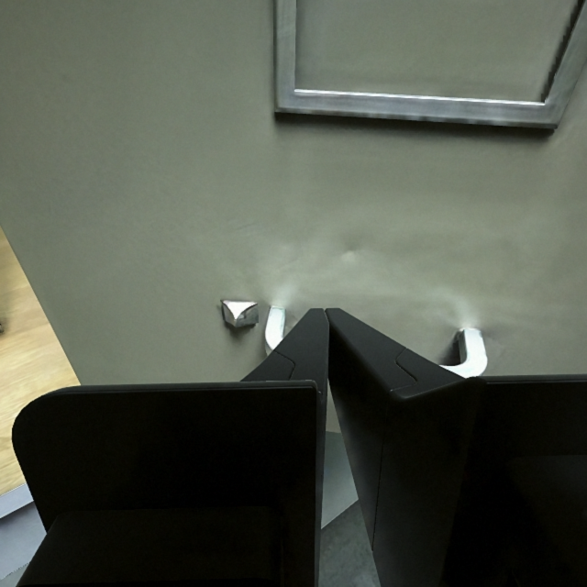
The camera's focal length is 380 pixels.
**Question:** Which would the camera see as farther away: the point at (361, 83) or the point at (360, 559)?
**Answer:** The point at (360, 559).

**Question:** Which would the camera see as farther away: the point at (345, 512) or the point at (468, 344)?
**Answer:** The point at (345, 512).

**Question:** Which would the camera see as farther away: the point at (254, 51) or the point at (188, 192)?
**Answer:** The point at (188, 192).

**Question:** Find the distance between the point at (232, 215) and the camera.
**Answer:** Somewhere near 15.5 centimetres.

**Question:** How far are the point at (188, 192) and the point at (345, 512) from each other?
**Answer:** About 123.6 centimetres apart.

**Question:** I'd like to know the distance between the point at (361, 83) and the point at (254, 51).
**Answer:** roughly 3.4 centimetres

